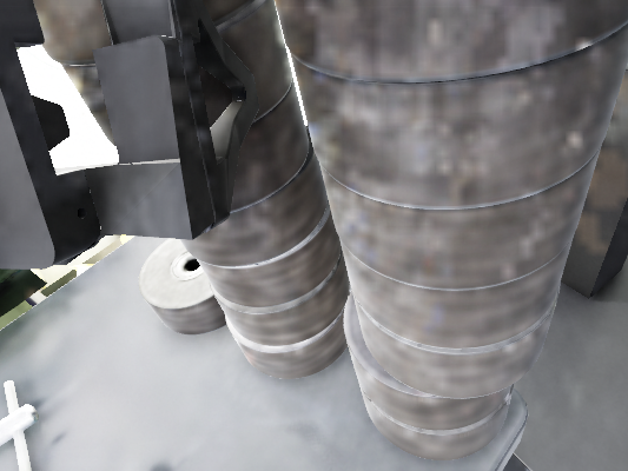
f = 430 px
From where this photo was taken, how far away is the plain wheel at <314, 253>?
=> 262 mm
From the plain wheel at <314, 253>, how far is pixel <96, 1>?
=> 163 mm
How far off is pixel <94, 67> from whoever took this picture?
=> 165 mm
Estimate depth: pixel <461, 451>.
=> 257 mm
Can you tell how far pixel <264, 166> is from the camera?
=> 208 mm
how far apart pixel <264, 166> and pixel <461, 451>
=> 202 mm
